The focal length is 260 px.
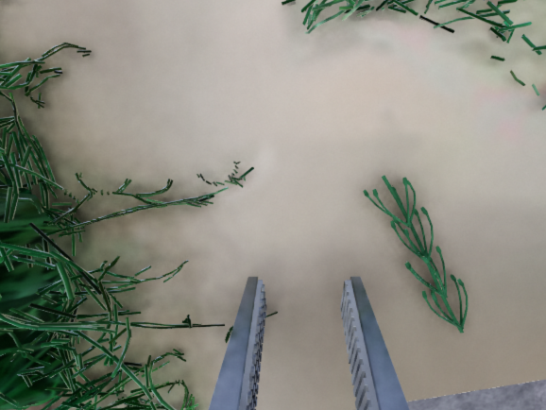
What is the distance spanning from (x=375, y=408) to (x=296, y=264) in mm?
94

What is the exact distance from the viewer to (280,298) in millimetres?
171

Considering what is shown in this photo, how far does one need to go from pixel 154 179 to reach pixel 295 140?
0.294 feet

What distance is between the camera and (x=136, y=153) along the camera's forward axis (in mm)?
166

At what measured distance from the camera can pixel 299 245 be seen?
0.168m

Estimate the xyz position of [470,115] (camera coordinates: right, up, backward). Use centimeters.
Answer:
(12.9, 5.8, -16.0)

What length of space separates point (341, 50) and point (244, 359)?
0.172 m

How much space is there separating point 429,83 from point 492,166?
0.228 ft

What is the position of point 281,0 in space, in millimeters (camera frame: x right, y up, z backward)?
(6, 123, -158)

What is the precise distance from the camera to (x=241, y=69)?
16.2 centimetres

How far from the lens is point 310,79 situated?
0.528 feet

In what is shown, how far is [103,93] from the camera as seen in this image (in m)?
0.165

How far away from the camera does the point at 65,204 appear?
166 mm

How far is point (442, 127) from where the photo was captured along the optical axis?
0.527 feet
